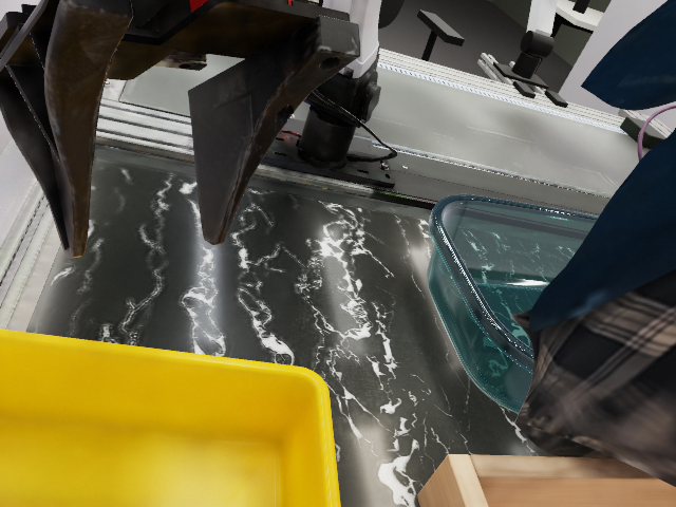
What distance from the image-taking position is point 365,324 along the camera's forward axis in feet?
1.654

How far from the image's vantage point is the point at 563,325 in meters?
0.376

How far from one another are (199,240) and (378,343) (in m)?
0.195

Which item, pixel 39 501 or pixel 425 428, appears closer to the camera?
pixel 39 501

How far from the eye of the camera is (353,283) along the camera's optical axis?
545 mm

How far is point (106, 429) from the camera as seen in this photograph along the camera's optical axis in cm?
34.7

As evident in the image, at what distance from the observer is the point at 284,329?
468 millimetres

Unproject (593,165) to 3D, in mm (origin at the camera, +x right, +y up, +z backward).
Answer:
(482, 167, -1042)

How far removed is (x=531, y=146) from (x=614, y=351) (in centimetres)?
73.4

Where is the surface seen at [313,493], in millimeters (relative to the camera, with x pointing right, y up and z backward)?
(-14, -134, -308)

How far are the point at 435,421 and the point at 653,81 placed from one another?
296 millimetres

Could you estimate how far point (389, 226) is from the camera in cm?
65.0

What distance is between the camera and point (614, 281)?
1.043 feet

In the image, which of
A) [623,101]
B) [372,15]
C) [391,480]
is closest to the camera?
[623,101]

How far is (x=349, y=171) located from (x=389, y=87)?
1.284 ft

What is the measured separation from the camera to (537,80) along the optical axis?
1.387m

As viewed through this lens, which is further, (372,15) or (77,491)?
(372,15)

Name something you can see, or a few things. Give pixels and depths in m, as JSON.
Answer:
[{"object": "navy blue garment", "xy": [589, 276], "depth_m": 0.310}]
